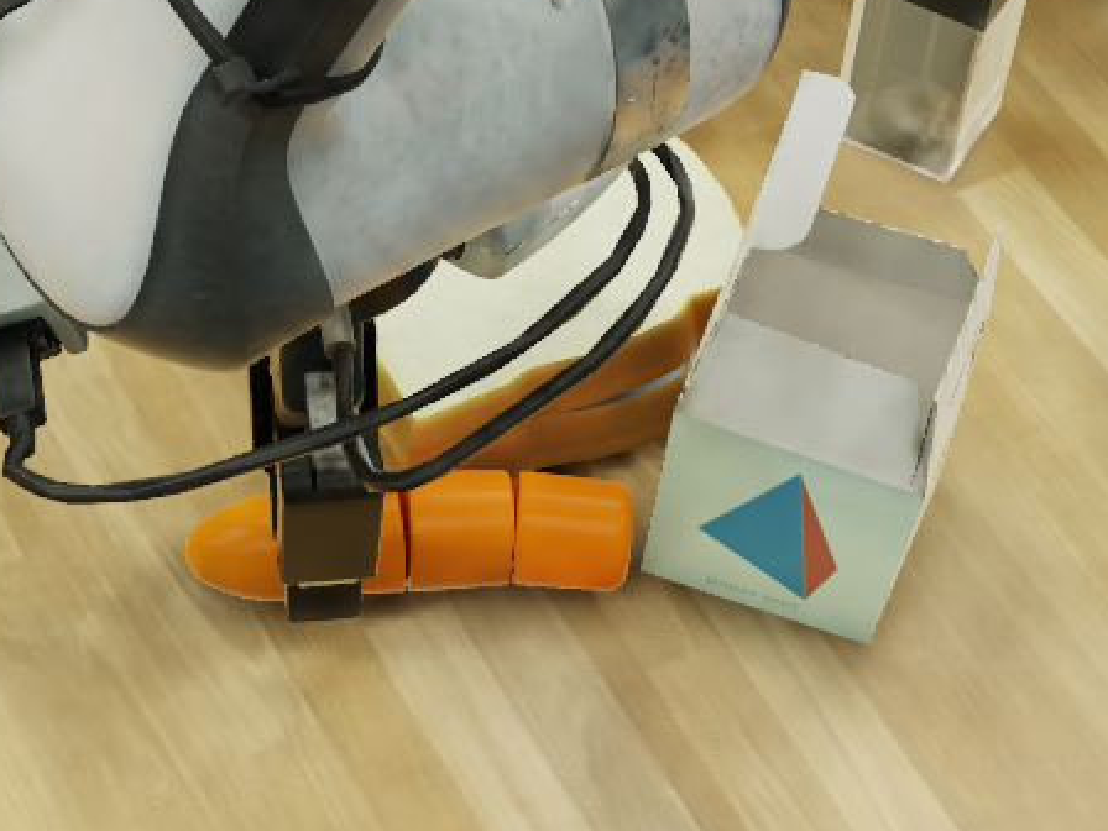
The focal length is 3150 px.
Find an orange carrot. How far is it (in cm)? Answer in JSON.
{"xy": [478, 540], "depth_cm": 92.5}
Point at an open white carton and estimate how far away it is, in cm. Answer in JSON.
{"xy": [780, 476], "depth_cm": 89.2}
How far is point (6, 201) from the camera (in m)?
0.641
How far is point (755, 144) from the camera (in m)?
1.058
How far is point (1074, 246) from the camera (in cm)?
102.6
